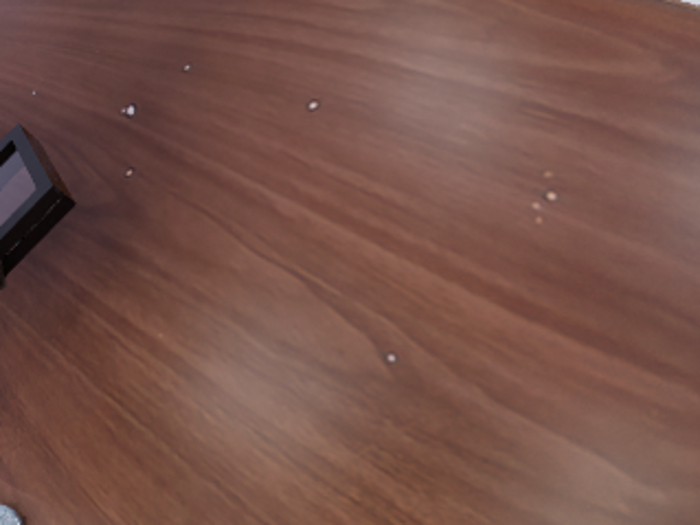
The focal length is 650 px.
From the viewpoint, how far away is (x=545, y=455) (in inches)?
9.21

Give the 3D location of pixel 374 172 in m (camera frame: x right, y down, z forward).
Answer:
(0.012, -0.044, 0.318)

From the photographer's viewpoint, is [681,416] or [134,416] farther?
[134,416]

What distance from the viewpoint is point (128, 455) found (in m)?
0.292

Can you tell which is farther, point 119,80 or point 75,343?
point 119,80

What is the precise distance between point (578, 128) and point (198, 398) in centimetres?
21.9

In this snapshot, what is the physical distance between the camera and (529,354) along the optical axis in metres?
0.254

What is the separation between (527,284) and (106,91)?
0.324 m

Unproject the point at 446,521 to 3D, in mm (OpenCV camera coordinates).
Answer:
(39, 99, 235)

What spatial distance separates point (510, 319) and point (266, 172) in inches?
6.05

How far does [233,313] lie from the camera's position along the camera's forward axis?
1.013 ft

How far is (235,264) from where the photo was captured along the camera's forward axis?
1.054 ft

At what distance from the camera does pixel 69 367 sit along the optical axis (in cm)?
32.8

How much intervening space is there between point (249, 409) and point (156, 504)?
0.063m

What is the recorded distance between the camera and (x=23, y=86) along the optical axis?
47.7 cm

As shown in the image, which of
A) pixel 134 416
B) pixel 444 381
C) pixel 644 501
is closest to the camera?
pixel 644 501

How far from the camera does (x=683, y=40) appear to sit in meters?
0.291
